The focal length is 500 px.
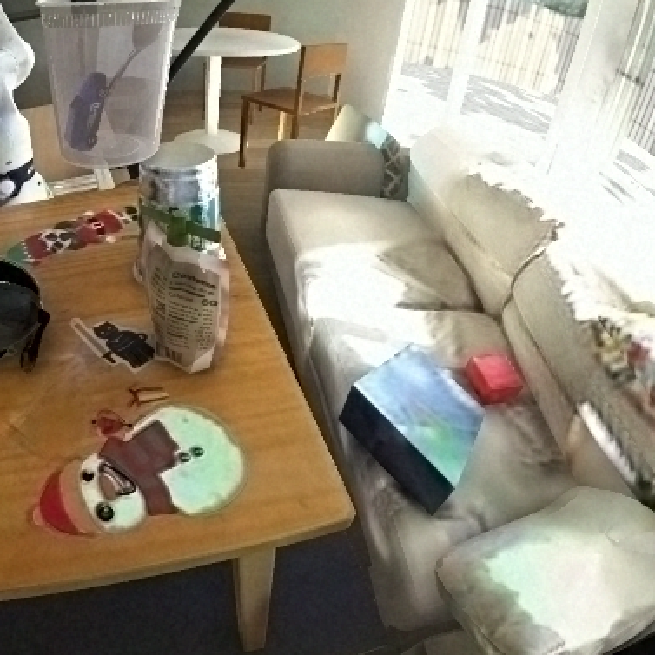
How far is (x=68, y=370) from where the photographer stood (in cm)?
36.0

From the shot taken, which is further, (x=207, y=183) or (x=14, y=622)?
(x=14, y=622)

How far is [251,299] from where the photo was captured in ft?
1.515

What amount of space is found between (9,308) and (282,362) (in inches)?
8.96

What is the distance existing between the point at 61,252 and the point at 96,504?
1.014 ft

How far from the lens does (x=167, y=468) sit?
0.314 metres

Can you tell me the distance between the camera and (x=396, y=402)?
1019 mm

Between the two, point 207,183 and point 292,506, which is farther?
point 207,183

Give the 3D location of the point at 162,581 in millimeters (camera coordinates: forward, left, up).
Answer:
(720, 273, -423)

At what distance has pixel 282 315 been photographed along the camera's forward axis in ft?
6.215

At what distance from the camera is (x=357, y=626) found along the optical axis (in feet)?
2.372

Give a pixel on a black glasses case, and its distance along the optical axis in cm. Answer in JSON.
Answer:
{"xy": [2, 306], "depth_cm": 32.5}

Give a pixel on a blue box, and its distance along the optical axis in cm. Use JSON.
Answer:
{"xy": [426, 426], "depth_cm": 98.8}

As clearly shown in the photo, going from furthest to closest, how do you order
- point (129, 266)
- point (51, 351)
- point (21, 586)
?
point (129, 266) → point (51, 351) → point (21, 586)

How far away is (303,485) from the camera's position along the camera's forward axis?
0.324 meters

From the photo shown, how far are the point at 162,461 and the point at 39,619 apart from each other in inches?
23.65

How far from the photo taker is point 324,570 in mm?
792

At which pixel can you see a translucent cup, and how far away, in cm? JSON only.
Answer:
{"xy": [101, 80], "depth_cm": 30.3}

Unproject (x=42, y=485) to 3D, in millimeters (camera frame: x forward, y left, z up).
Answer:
(282, 192, -104)

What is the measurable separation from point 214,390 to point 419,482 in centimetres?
69.7
